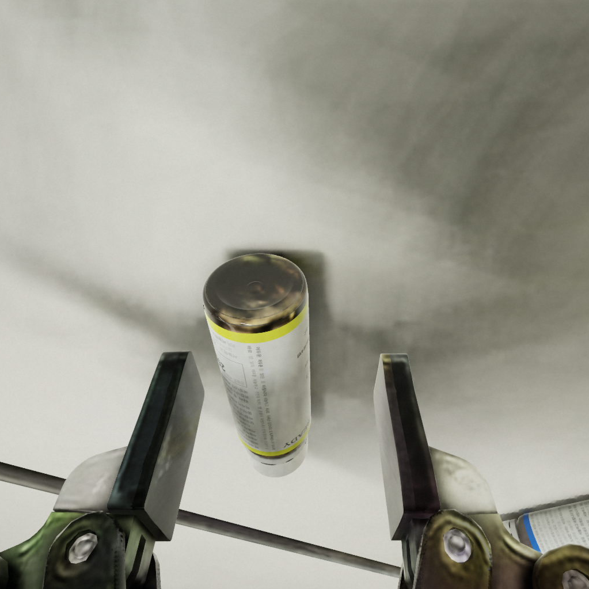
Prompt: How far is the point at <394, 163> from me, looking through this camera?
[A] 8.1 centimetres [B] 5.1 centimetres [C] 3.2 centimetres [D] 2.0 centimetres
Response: A

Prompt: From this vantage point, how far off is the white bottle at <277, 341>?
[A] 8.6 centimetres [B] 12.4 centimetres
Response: A

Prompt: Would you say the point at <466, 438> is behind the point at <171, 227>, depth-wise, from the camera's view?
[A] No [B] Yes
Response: B

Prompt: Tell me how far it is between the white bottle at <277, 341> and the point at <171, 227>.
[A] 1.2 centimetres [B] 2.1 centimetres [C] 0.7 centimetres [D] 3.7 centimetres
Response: D

